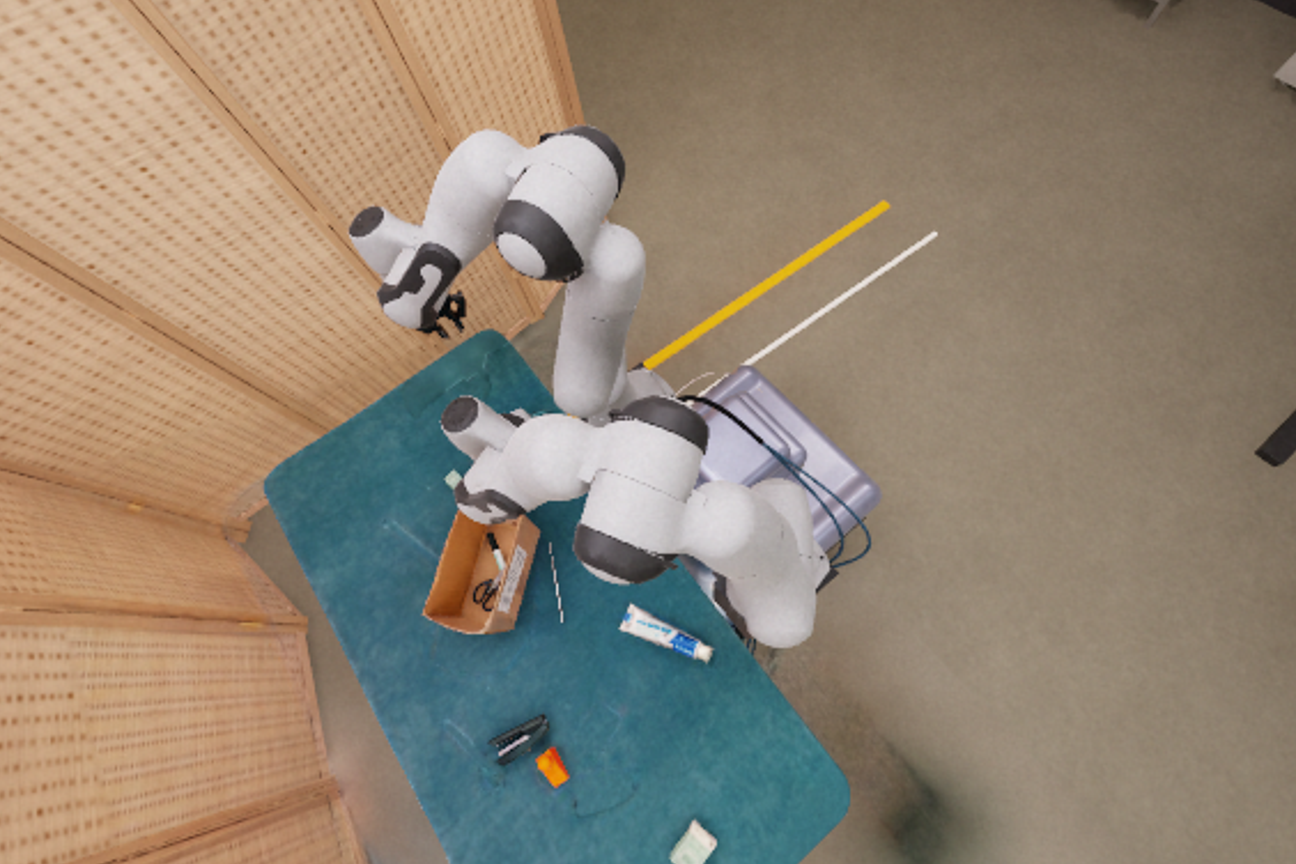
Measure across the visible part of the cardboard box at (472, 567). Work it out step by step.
Physical size ≈ 18.0 cm
Endpoints: (441, 559), (525, 582)
Apparent size = √((525 − 441)² + (582 − 559)²) = 87 px
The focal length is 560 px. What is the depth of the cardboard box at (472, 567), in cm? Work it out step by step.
Depth = focal length × physical size ÷ apparent size = 560 × 18.0 ÷ 87 = 115.9 cm
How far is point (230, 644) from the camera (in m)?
1.656
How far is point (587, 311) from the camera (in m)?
0.816
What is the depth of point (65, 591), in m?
1.276
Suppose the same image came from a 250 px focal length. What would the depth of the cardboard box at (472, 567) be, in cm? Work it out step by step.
Depth = focal length × physical size ÷ apparent size = 250 × 18.0 ÷ 87 = 51.7 cm
